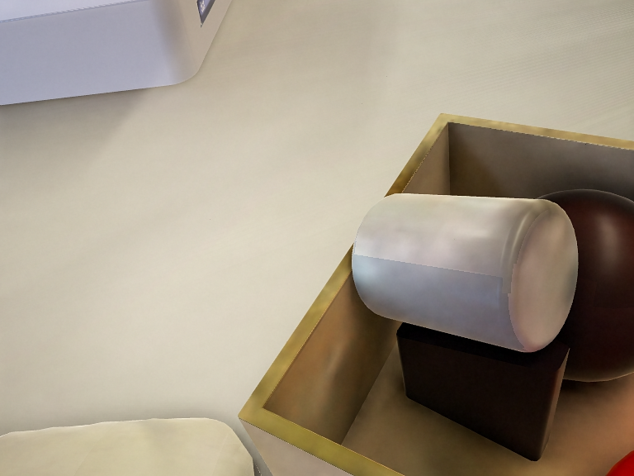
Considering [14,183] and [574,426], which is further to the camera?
[14,183]

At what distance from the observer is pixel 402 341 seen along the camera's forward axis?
15.9 centimetres

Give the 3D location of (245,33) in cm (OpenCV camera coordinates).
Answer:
(-5.1, -14.5, 40.3)

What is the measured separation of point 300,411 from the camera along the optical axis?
0.144 m

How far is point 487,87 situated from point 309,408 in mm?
218

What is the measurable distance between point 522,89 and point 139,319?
0.220 metres

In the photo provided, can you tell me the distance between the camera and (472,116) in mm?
287

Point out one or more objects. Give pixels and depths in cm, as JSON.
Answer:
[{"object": "white cylinder", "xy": [491, 245], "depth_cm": 11.9}]

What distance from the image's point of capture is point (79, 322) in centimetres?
23.9

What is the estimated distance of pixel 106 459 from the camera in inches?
6.61

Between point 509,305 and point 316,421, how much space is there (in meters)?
0.065

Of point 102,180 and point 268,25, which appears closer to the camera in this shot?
point 102,180

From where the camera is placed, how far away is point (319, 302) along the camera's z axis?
0.473 feet

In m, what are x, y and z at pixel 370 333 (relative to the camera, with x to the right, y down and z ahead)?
(0.016, 0.029, 0.173)

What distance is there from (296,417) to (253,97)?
0.238m

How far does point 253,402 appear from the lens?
5.02 inches

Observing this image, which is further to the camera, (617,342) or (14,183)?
(14,183)

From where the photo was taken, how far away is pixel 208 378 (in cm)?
20.7
